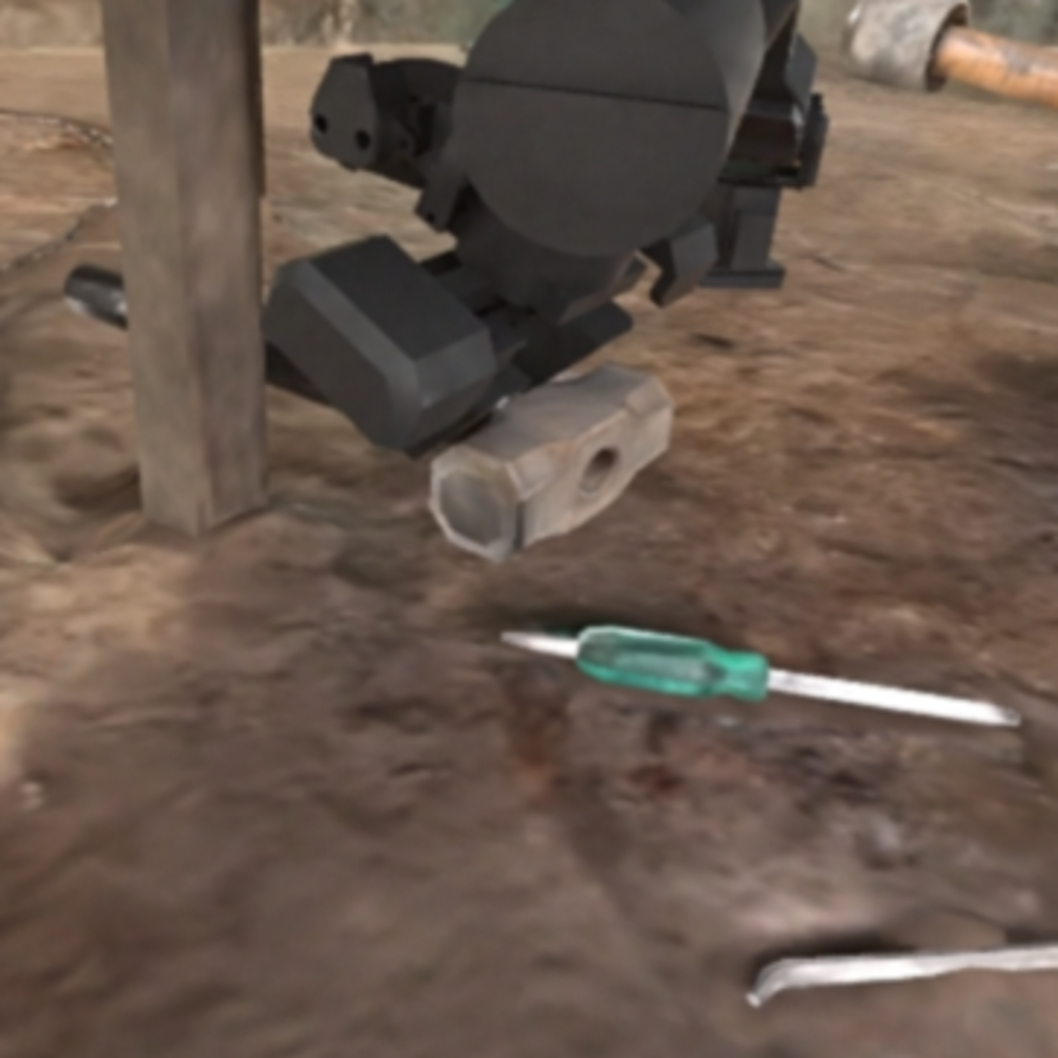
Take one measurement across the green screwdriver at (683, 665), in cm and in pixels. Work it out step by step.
Real size ≈ 16.4 cm
Endpoints: (501, 635), (1019, 721)
Size in pixels = √((1019 − 501)² + (721 − 635)²) = 525 px
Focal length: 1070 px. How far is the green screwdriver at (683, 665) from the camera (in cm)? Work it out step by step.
Distance = focal length × real size ÷ size in pixels = 1070 × 16.4 ÷ 525 = 33.4 cm
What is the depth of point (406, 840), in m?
0.297
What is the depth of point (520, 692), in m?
0.345
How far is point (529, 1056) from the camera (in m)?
0.244
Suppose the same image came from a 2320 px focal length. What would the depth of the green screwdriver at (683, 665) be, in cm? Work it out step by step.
Distance = focal length × real size ÷ size in pixels = 2320 × 16.4 ÷ 525 = 72.5 cm
